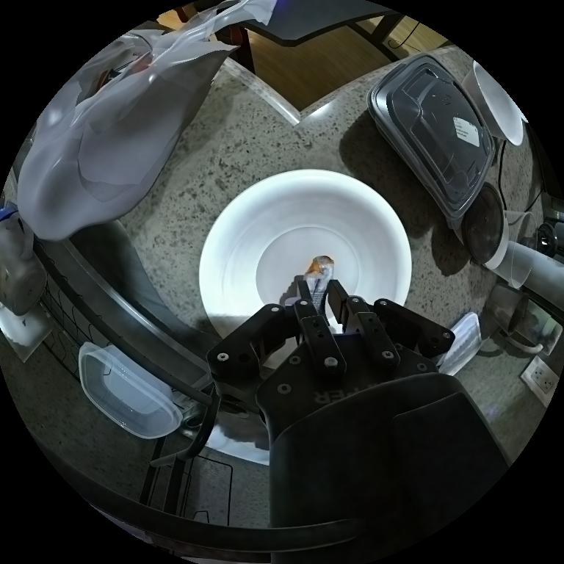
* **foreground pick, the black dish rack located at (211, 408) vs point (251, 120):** point (251, 120)
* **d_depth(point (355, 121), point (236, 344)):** 7.5 centimeters
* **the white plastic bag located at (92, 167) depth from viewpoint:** 10.7 centimeters
